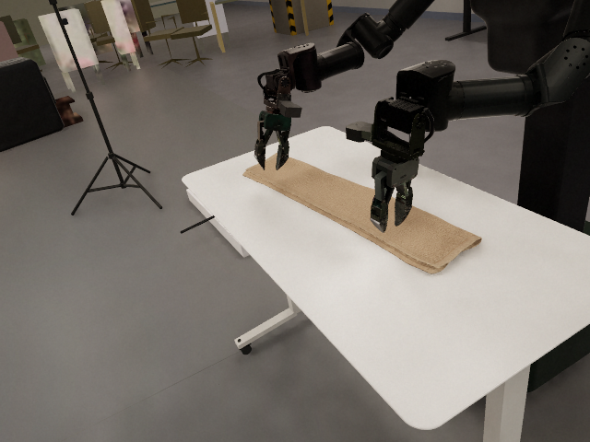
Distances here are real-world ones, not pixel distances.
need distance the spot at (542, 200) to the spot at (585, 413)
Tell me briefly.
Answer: Around 69 centimeters, point to point.
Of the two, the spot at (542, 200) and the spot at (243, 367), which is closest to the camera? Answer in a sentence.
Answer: I'd say the spot at (542, 200).
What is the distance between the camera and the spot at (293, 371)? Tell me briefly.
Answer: Roughly 183 centimeters.
